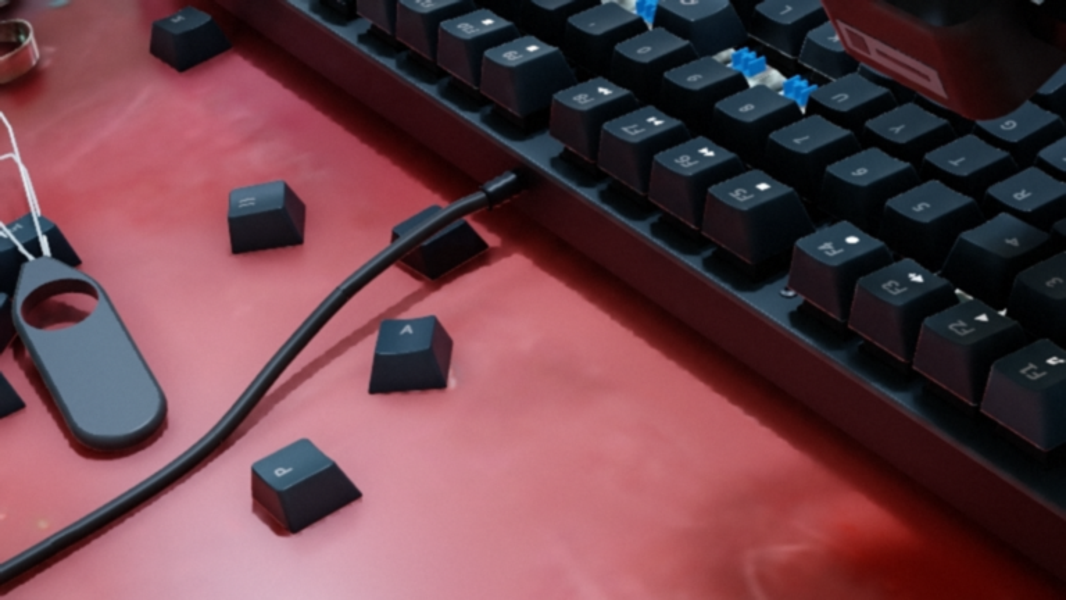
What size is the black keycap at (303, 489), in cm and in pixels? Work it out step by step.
True size ≈ 1.8 cm
Edges: (281, 448), (320, 519)
Apparent size = sqrt((320 - 281)^2 + (519 - 448)^2) = 81 px
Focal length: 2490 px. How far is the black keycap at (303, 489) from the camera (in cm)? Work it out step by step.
Distance from the camera = focal length * true size / apparent size = 2490 * 1.8 / 81 = 55.3 cm
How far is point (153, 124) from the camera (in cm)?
67.7
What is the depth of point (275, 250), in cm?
61.7
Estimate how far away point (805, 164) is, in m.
0.543
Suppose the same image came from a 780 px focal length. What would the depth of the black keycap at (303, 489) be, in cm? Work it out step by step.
Distance from the camera = focal length * true size / apparent size = 780 * 1.8 / 81 = 17.3 cm
